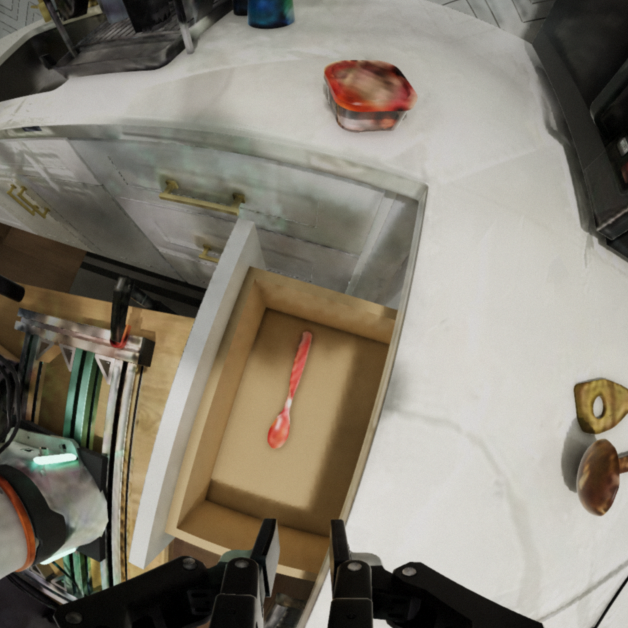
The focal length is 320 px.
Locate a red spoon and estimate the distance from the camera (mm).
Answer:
[273,437], 411 mm

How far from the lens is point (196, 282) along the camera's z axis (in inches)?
40.68

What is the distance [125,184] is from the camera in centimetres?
49.4

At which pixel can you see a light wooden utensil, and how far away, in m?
(617, 394), 0.234 m

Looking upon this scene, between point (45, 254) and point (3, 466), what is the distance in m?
1.515

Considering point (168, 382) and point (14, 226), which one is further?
point (14, 226)

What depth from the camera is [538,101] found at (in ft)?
1.194

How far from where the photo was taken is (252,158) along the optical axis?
14.24 inches

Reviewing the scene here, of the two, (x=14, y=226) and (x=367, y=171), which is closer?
(x=367, y=171)

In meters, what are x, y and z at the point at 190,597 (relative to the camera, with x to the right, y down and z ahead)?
(-0.042, 0.097, 0.074)

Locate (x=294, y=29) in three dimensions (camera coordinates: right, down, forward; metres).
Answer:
(-0.033, -0.462, 0.375)

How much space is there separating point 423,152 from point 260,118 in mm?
184

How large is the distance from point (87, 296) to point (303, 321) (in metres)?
1.224

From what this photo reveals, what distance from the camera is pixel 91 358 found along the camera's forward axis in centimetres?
37.8

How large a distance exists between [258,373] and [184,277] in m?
0.701

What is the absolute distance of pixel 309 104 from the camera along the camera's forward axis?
1.043 ft

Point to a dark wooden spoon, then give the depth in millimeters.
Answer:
[591, 481], 170 millimeters

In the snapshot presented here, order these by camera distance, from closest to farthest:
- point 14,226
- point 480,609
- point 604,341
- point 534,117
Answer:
point 480,609 → point 604,341 → point 534,117 → point 14,226

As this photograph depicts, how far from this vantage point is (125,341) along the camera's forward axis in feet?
1.255

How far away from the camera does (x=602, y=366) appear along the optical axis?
25.0cm
